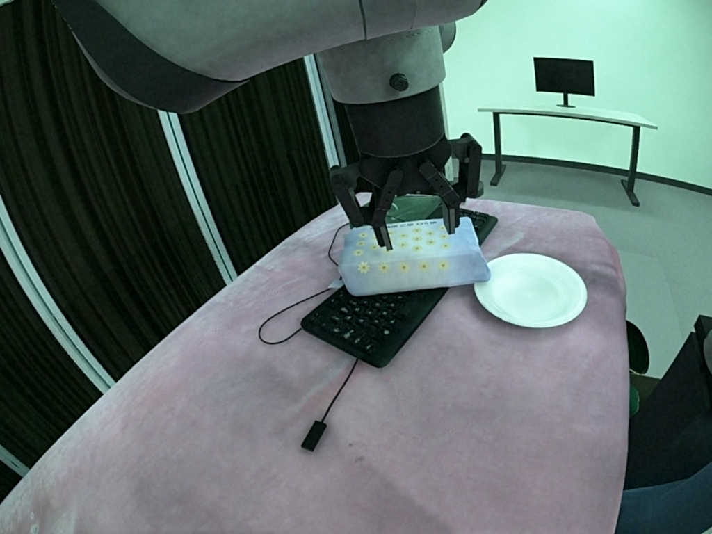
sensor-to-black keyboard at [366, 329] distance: 420 mm.
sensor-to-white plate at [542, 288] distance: 430 mm.
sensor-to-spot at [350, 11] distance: 80 mm.
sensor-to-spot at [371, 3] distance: 78 mm.
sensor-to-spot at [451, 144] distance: 247 mm.
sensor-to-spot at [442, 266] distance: 445 mm.
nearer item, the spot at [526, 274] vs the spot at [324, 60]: The spot at [324, 60].
